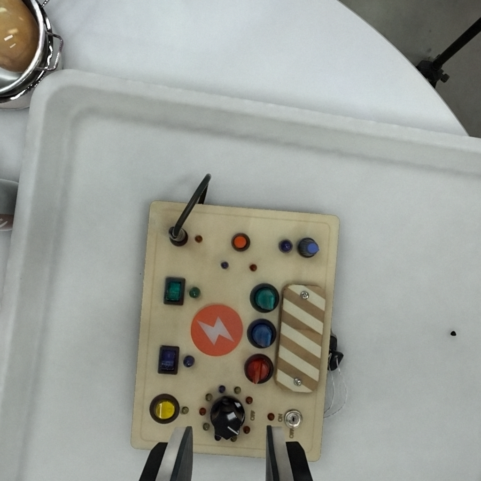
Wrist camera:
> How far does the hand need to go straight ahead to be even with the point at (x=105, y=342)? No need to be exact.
15cm
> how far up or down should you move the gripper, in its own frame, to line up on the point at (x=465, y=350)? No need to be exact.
down by 2cm
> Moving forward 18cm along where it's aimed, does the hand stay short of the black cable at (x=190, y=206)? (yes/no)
no
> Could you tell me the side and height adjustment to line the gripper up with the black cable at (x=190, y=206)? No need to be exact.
left by 3cm, up by 10cm
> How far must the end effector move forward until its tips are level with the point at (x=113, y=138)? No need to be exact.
16cm
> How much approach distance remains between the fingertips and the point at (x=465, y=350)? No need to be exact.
16cm
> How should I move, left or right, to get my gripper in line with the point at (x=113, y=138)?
left
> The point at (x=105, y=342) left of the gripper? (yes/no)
yes
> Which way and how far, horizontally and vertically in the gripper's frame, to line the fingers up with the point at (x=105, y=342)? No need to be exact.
left by 11cm, down by 1cm
